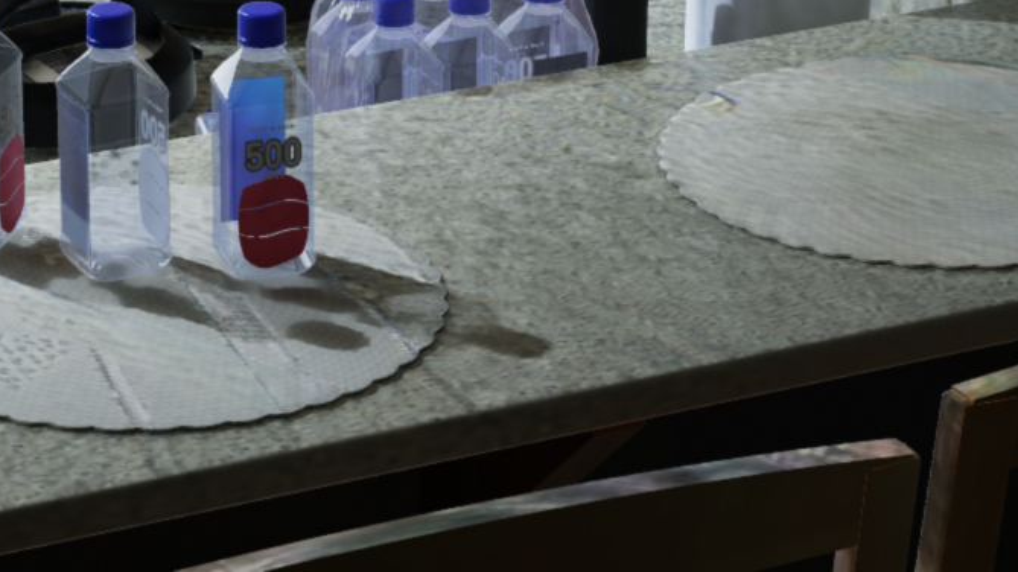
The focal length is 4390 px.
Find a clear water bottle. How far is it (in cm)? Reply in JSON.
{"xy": [242, 143], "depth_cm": 284.2}
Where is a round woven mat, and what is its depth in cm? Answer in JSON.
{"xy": [942, 183], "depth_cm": 305.0}
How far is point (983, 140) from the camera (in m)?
3.12
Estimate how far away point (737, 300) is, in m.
2.87
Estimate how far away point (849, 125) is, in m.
3.15
